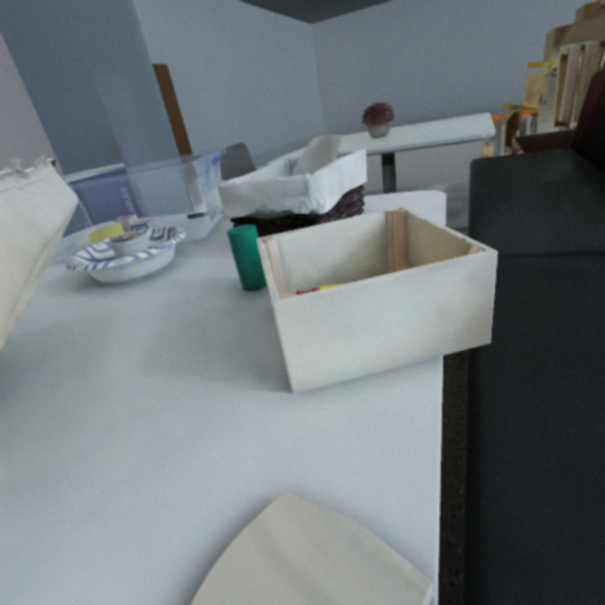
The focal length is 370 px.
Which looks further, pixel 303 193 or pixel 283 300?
pixel 303 193

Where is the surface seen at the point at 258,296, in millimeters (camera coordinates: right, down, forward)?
(-43, -6, 364)

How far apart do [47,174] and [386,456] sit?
330mm

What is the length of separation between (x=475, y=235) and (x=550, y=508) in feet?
2.80

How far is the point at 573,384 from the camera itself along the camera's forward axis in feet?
1.72

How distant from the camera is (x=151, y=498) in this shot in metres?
0.18

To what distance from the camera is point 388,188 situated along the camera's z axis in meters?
1.58

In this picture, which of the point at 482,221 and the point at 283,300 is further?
the point at 482,221

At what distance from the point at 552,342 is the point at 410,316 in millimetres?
529

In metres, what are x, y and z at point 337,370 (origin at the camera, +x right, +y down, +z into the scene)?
(0.021, 0.041, 0.227)

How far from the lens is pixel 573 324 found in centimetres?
64.5

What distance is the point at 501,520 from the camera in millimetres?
384

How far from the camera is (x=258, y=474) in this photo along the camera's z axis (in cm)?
18.2

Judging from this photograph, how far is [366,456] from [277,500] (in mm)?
48

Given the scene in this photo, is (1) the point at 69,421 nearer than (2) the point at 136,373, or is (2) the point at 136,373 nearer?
(1) the point at 69,421

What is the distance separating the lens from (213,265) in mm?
469

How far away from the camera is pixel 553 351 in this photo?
593mm
